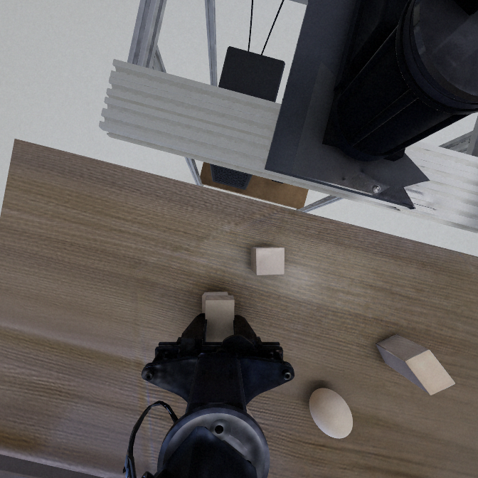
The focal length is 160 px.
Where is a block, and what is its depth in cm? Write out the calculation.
Pixel: (426, 365)
Edges: (405, 377), (426, 348)
Size in the image = √((426 − 405)² + (377 − 348)²) = 36 px
Actual size ≈ 4.0 cm
Distance = focal length × actual size / size in the image = 160 × 4.0 / 36 = 17.8 cm
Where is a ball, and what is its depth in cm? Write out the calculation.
Pixel: (336, 415)
Edges: (318, 426), (344, 400)
Size in the image = √((344 − 318)² + (426 − 400)²) = 37 px
Actual size ≈ 4.1 cm
Distance = focal length × actual size / size in the image = 160 × 4.1 / 37 = 17.7 cm
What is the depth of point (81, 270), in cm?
20.0
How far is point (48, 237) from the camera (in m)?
0.20
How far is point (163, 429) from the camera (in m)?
0.21
